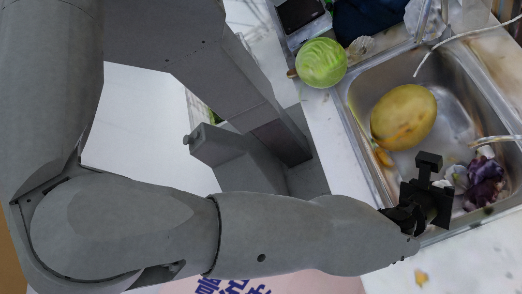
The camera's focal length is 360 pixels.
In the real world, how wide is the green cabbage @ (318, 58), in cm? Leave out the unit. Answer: 13.6
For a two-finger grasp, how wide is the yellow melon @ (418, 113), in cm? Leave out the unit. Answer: 20.8
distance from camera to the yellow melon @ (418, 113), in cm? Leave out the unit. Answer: 97.5
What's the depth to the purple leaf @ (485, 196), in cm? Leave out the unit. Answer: 90.5
